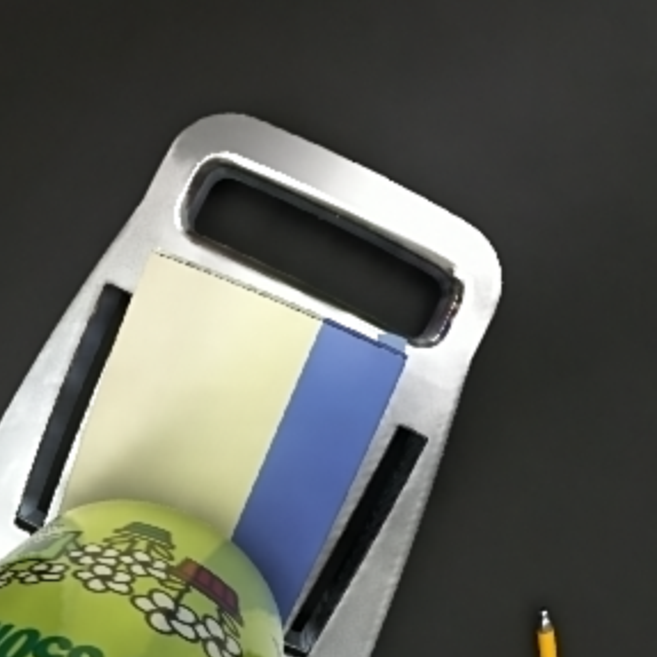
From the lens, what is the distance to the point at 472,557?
0.21 metres

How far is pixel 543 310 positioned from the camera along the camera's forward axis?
0.21m

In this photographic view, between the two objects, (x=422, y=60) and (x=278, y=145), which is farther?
(x=422, y=60)

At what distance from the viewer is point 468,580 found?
0.675 ft

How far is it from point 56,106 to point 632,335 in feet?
0.86

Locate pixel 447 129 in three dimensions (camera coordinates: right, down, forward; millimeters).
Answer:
(48, -82, 211)

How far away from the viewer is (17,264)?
0.20m

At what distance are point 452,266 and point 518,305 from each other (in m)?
0.04

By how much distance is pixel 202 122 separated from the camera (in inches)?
7.15

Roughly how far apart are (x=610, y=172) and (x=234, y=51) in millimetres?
165

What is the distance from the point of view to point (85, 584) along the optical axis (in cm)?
7.8

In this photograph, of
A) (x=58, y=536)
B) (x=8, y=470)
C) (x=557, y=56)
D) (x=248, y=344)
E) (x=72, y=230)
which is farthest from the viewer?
(x=557, y=56)

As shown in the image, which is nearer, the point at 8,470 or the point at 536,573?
the point at 8,470

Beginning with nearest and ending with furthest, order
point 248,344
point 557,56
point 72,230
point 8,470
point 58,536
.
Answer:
point 58,536
point 248,344
point 8,470
point 72,230
point 557,56

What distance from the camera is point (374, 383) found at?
0.14 m

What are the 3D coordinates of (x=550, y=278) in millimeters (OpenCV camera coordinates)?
(91, -23, 213)

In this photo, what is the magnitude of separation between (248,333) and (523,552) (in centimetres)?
15.6

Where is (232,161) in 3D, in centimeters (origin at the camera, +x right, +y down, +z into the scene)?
(-3.2, -5.9, 18.3)

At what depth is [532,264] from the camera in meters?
0.21

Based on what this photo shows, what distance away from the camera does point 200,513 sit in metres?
0.13

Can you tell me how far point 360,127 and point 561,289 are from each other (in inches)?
4.05

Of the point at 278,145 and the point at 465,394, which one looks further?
the point at 465,394

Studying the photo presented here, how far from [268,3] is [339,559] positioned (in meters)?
0.23
